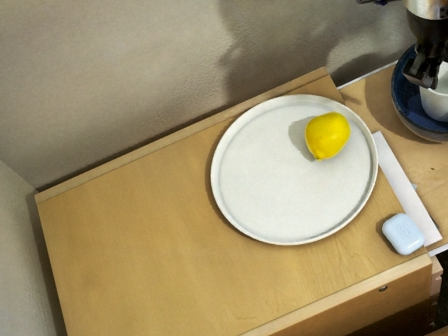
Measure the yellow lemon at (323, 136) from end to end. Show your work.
Real span ≈ 7.0 cm
Edges: (306, 142), (350, 128)
Apparent span = √((350 − 306)² + (142 − 128)²) = 46 px
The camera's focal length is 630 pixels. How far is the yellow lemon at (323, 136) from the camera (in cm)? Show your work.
Distance from the camera = focal length × real span / apparent span = 630 × 7.0 / 46 = 95.9 cm
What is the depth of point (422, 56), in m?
0.78
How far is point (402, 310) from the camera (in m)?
1.05
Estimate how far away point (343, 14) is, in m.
1.13
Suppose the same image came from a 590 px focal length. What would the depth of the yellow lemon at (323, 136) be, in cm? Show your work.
Distance from the camera = focal length × real span / apparent span = 590 × 7.0 / 46 = 89.8 cm
